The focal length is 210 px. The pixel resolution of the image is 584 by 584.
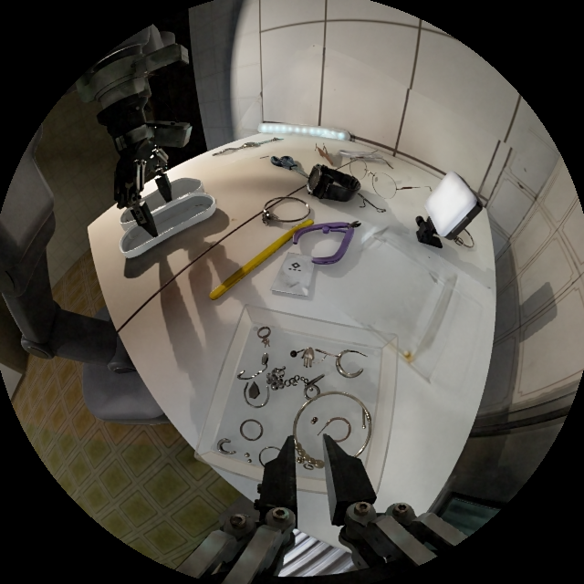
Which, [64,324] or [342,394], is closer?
[342,394]

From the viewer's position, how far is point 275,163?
366mm

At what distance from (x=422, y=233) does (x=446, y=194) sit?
66 mm

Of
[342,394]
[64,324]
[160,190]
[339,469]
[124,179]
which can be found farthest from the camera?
[64,324]

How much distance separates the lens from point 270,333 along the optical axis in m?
0.17

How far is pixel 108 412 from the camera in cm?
48.1

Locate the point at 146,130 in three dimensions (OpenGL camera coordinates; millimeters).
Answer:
(-169, 186, -147)

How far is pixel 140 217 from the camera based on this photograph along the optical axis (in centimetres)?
19.9

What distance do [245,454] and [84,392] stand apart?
0.99 metres

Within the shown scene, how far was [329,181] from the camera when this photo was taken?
262mm

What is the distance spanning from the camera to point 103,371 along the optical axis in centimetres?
55.9

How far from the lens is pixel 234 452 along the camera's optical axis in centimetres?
12.0

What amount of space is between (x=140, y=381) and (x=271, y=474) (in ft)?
2.54

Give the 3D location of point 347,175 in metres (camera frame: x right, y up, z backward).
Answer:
(0.093, 0.196, -0.305)

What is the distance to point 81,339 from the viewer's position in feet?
1.44

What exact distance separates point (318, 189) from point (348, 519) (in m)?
0.33

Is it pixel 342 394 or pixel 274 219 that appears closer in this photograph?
pixel 342 394
